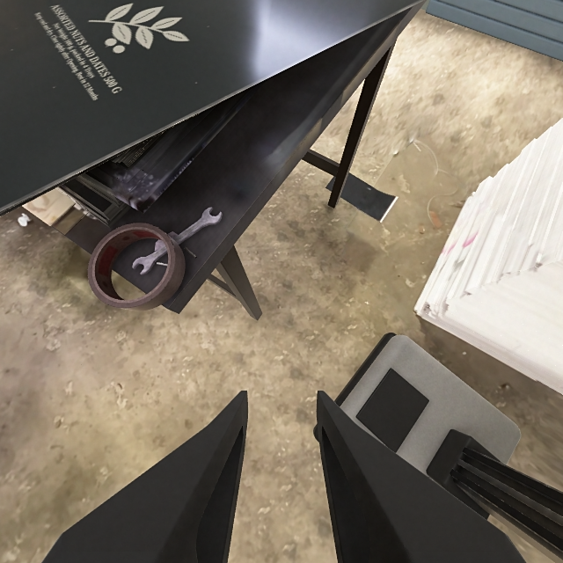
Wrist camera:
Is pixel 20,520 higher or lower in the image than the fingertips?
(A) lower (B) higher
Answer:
A
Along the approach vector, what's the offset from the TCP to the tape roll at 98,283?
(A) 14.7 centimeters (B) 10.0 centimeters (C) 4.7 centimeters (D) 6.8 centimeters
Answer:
A
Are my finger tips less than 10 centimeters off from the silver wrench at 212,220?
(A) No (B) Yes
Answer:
A
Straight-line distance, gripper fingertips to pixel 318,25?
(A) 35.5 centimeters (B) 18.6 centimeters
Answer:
A
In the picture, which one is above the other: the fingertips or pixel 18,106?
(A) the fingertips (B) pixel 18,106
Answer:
B
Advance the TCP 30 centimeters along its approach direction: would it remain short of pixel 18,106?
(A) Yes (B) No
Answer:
B
